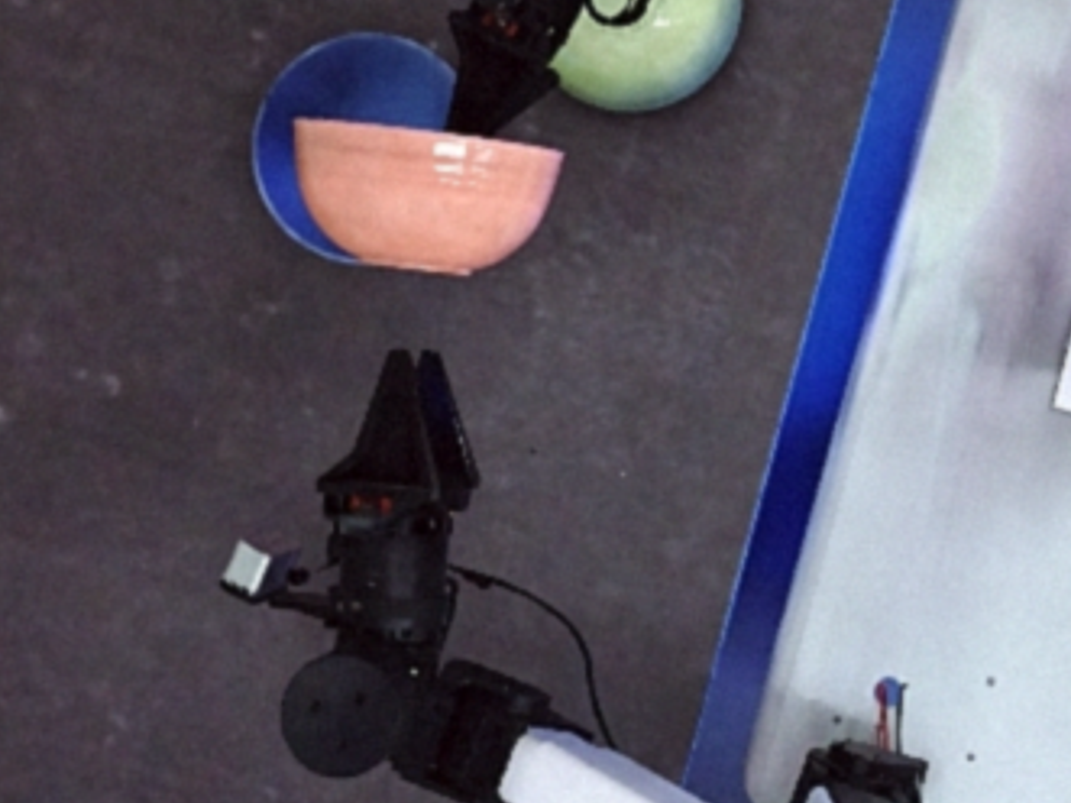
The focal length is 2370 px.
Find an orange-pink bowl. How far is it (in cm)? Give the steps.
Location: (486, 205)
Edge pixels: (297, 185), (543, 212)
Span in pixels = sqrt((543 - 297)^2 + (212 - 185)^2) = 247 px
Actual span: about 13.1 cm
Depth = focal length * actual span / span in pixels = 2370 * 13.1 / 247 = 125.7 cm
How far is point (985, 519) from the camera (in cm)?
155.5
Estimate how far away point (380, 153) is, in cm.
123.3
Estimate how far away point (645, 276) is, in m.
1.572
